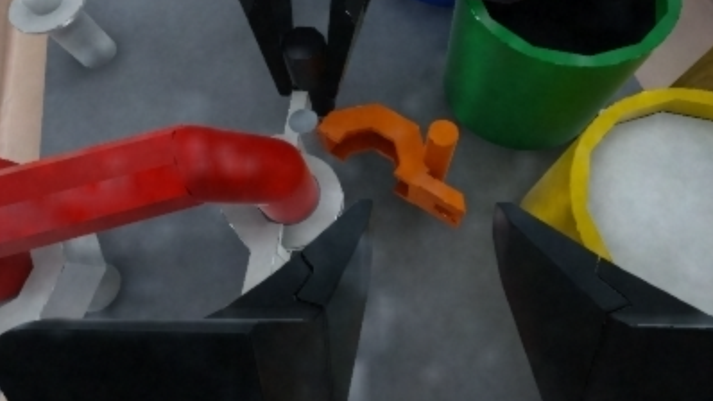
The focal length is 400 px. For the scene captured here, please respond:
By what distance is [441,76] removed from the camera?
0.756ft

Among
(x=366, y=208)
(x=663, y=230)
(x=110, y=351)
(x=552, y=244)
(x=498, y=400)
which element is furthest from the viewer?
(x=498, y=400)

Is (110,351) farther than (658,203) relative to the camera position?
No

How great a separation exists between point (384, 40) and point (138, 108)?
15.3 cm

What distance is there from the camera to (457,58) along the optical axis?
186mm

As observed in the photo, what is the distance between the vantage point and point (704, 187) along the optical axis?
5.12 inches

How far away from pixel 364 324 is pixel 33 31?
0.228 metres

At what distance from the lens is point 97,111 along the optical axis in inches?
9.68

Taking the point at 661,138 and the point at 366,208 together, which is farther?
the point at 661,138

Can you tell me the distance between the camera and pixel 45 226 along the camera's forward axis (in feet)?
0.373

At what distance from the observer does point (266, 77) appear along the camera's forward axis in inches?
9.53

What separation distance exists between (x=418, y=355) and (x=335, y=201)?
0.270 feet

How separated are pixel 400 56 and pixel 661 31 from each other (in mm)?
134

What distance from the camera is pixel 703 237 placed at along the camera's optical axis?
0.125 meters

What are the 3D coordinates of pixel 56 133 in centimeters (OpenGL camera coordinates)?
(-17.2, 4.1, -24.4)

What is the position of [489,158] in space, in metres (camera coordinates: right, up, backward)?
(0.074, 0.024, -0.211)

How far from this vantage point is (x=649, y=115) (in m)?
0.142

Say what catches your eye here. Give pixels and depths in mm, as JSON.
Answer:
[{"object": "clamp", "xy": [301, 131], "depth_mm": 169}, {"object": "bent red pipe", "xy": [77, 196], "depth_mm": 111}]
